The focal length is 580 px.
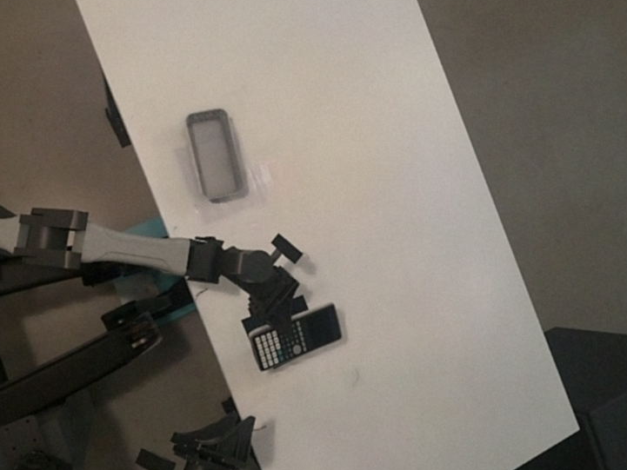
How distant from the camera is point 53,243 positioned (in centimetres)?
90.7

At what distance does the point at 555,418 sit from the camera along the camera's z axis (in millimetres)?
1491

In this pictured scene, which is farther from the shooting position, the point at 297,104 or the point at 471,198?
the point at 471,198

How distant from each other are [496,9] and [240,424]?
213.3 cm

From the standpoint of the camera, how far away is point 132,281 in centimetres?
187.3

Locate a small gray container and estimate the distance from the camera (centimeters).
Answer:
(223, 175), 126.4 centimeters

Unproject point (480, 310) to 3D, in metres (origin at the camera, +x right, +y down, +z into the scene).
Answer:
(0.410, 0.186, 1.447)

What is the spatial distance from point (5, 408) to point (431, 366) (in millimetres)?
972

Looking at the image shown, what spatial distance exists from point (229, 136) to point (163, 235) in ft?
2.545

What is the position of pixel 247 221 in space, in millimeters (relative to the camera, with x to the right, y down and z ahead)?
(-146, -31, 1278)

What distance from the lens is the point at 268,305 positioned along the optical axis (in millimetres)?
1085

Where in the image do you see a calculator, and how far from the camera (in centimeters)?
[283, 350], 115.7 centimeters

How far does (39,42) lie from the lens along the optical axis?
187.3 centimetres

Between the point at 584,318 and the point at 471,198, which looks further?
the point at 584,318

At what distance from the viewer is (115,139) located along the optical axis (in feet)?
6.322

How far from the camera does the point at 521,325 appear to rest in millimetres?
1481

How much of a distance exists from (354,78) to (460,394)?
80.0 cm

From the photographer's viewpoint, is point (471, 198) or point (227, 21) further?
point (471, 198)

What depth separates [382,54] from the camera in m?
1.415
